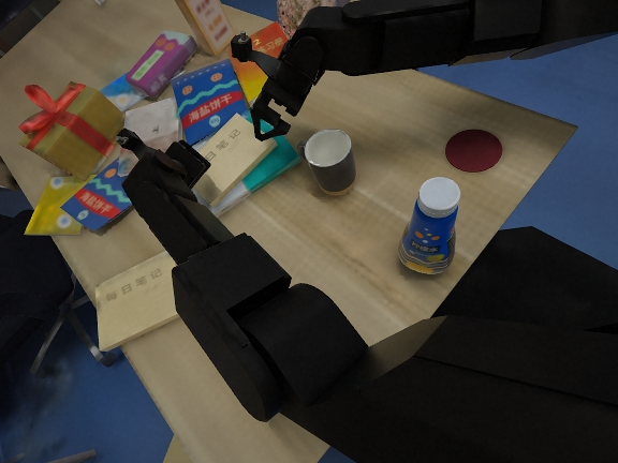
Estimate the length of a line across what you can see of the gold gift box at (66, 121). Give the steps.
Real span ≈ 21.0 cm
Opposite edges: (44, 159), (88, 86)
Span in the image = sqrt((88 - 44)^2 + (159 - 86)^2) = 85 px
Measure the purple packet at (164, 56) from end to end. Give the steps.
Real span ≈ 20.9 cm
Opposite edges: (136, 90), (184, 34)
Span in the image = sqrt((184 - 136)^2 + (90 - 34)^2) = 74 px
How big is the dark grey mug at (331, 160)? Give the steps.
Real span ≈ 12.5 cm
Opposite edges: (317, 132), (347, 191)
Span in the image = sqrt((347 - 317)^2 + (191 - 132)^2) = 66 px
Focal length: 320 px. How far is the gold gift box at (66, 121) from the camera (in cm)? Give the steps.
Depth = focal length * real span / span in the image = 320 * 21.0 / 85 = 79.1 cm
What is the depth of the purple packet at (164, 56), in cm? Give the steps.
Depth = focal length * real span / span in the image = 320 * 20.9 / 74 = 90.4 cm
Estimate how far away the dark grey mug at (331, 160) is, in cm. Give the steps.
Depth = focal length * real span / span in the image = 320 * 12.5 / 66 = 60.6 cm
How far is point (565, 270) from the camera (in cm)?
87.3
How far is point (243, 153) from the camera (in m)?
0.68
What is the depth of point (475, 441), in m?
0.14
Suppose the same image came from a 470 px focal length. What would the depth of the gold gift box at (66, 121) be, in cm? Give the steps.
Depth = focal length * real span / span in the image = 470 * 21.0 / 85 = 116.1 cm
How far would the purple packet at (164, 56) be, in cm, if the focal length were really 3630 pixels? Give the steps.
Depth = focal length * real span / span in the image = 3630 * 20.9 / 74 = 1025.2 cm
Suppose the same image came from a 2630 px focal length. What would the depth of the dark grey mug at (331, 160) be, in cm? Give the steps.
Depth = focal length * real span / span in the image = 2630 * 12.5 / 66 = 498.1 cm
